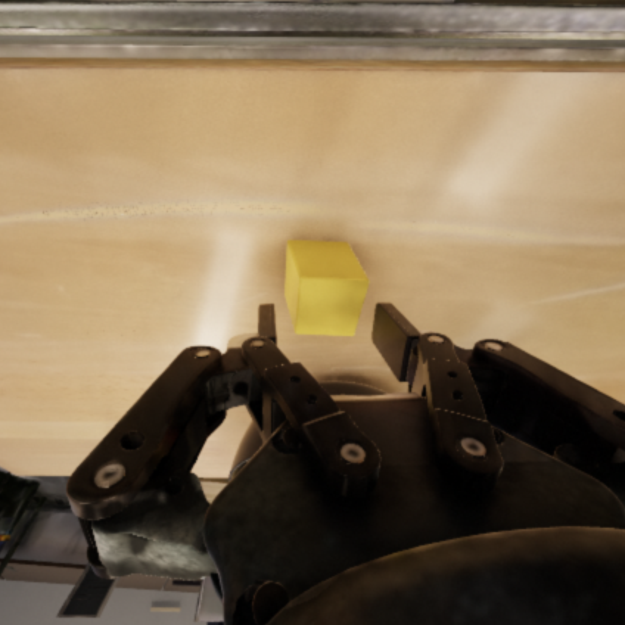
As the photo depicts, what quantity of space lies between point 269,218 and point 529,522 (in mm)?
148

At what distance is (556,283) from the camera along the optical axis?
205mm

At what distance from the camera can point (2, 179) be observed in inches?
5.61

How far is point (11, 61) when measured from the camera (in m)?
0.122

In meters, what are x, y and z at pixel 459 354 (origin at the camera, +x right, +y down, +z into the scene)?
(0.053, 0.016, 0.124)

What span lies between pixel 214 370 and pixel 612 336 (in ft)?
0.912

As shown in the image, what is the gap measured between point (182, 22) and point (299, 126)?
87mm

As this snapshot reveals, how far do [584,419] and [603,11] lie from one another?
194 mm

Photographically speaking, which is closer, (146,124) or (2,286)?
(146,124)

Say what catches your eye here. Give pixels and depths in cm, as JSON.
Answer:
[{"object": "yellow block", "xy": [316, 291], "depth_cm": 15.6}]

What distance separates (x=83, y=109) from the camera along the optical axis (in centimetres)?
12.7

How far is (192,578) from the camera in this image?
0.063m

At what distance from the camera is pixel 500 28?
0.554ft

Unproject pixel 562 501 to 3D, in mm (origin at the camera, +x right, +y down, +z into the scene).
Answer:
(49, 38, 67)

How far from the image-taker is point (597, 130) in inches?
5.76

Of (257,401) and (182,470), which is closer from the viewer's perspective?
(182,470)

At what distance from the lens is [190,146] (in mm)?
139
